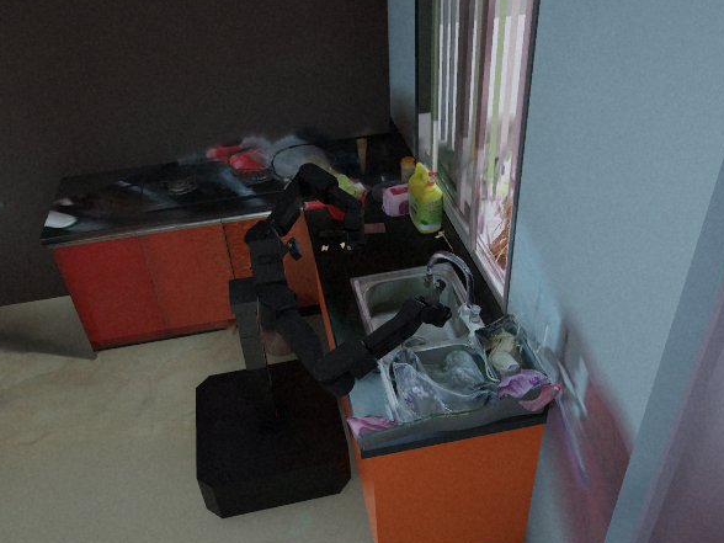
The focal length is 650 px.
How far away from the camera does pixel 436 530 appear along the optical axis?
2.305m

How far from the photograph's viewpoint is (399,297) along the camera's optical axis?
2.677 metres

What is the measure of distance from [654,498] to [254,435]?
1.577 meters

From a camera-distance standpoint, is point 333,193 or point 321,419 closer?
point 333,193

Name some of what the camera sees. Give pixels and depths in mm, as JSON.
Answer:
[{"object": "yellow dish soap bottle", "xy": [431, 195], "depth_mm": 2711}, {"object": "sliding window sash", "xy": [452, 164], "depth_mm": 2612}, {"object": "beige dishcloth", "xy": [504, 340], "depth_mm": 2051}, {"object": "purple cloth", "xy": [525, 379], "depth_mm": 1951}]

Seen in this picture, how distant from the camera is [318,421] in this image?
8.925 feet

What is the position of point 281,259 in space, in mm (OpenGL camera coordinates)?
(-284, 43, -2271)

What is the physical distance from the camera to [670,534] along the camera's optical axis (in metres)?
1.651

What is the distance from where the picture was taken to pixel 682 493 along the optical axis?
1.565 meters

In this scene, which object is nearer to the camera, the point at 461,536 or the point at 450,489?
the point at 450,489

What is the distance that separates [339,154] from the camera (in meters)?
3.464

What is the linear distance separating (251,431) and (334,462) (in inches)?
15.19

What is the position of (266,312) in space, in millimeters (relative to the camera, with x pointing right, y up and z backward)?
(-311, -132, -2110)

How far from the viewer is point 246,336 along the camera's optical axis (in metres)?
2.391

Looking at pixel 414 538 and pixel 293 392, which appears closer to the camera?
pixel 414 538

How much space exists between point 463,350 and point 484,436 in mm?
360

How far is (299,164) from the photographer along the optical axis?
3228 millimetres

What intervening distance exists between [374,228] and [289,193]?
48.6 cm
